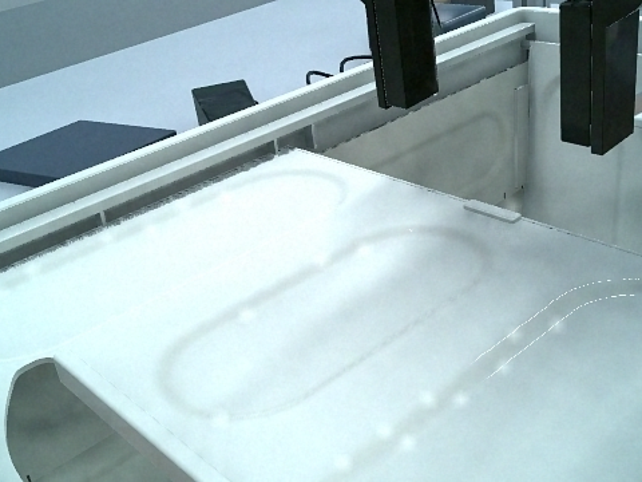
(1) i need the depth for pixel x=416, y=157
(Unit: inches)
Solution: 18.2 inches
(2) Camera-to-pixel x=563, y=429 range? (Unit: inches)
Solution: 7.9 inches
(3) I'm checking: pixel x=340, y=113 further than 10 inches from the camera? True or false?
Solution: True
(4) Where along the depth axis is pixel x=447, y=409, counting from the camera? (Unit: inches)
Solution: 8.3 inches
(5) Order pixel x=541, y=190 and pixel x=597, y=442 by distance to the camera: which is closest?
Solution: Pixel x=597, y=442
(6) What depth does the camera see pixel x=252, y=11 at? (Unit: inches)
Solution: 68.6 inches
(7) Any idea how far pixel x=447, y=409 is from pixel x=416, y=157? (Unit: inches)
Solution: 10.5 inches
